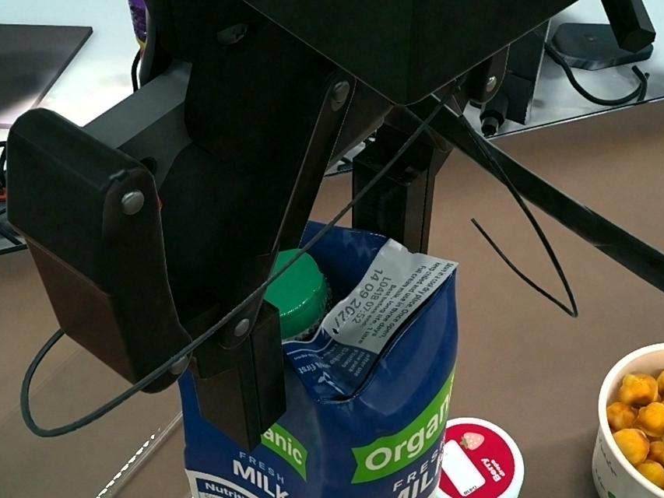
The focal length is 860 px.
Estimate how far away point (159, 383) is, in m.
0.177
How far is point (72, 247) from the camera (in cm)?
14.8
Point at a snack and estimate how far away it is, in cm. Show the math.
Pixel: (641, 388)
Opposite edges: (619, 391), (657, 391)
Apparent size = 657 - 619 = 38 px
Real size ≈ 2.3 cm
Distance = focal length * real size / apparent size = 860 * 2.3 / 38 = 52.1 cm
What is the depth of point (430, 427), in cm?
25.2
